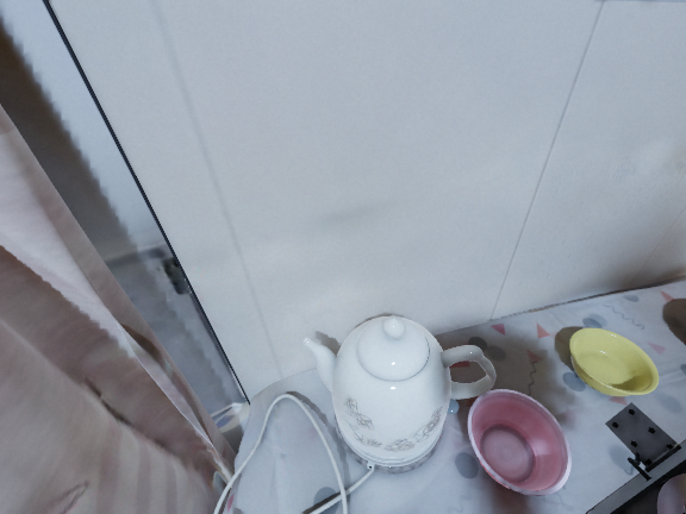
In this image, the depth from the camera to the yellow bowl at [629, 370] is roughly 44 cm.
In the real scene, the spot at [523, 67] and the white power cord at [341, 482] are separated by 49 cm, point to point.
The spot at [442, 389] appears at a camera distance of 33 cm.
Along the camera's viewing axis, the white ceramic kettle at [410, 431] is 32 cm out.
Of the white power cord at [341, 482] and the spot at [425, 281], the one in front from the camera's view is the white power cord at [341, 482].
